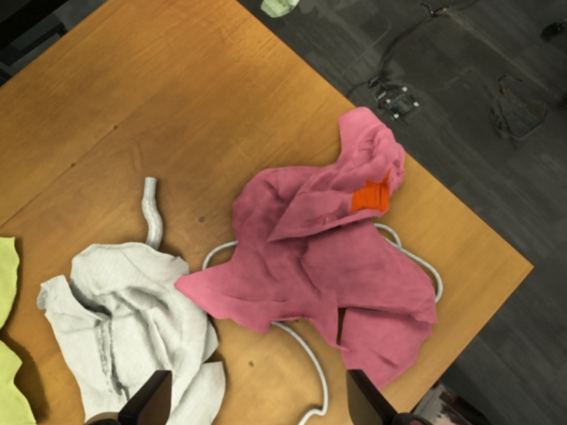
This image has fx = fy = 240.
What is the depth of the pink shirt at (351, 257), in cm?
23.2
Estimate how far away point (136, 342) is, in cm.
22.2
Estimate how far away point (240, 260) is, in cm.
25.6
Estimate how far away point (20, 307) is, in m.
0.267
